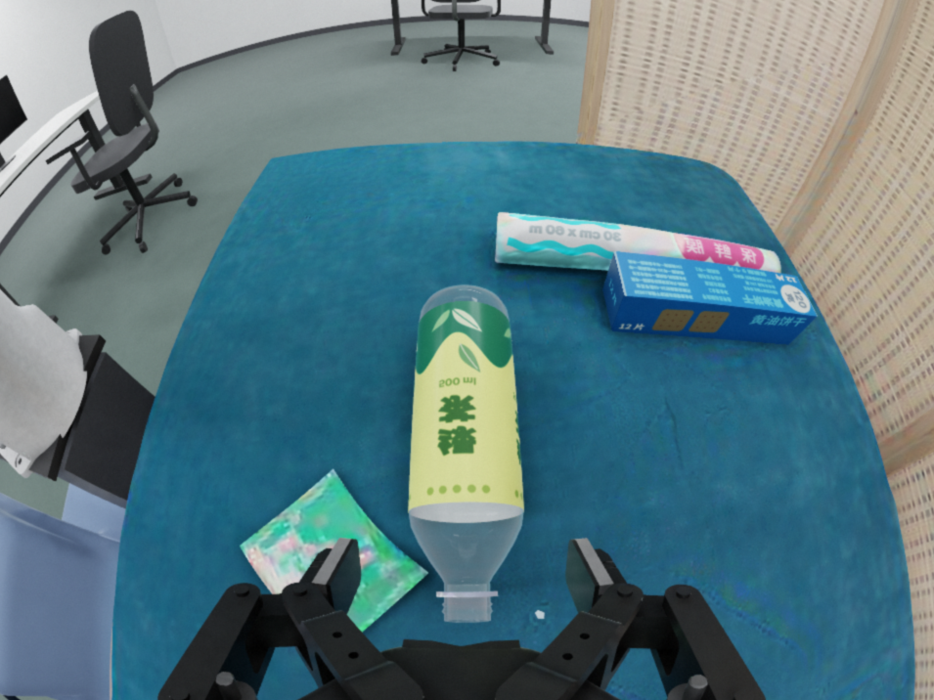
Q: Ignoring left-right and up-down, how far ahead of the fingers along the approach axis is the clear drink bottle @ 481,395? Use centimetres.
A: 7.8 cm.
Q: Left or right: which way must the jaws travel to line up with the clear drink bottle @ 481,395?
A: Right.
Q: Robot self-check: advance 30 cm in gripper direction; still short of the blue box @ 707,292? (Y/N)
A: N.
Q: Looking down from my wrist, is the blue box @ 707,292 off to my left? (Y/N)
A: N.
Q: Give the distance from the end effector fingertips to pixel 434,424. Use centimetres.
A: 8.3 cm.
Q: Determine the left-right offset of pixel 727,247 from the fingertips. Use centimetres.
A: Right 25.5 cm.
